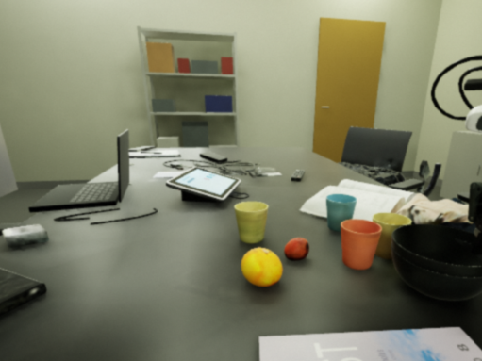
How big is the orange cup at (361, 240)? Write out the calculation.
Real size: about 10.3 cm
Endpoints: (361, 219), (361, 269)
Size in pixels = 269 - 219 = 50 px
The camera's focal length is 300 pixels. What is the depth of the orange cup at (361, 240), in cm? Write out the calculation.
Distance from the camera = focal length * real size / size in pixels = 300 * 10.3 / 50 = 61.8 cm
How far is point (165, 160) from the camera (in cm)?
172.3
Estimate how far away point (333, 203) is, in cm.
73.8
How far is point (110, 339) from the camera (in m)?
0.407
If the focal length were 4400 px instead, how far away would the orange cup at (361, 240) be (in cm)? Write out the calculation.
Distance from the camera = focal length * real size / size in pixels = 4400 * 10.3 / 50 = 906.4 cm
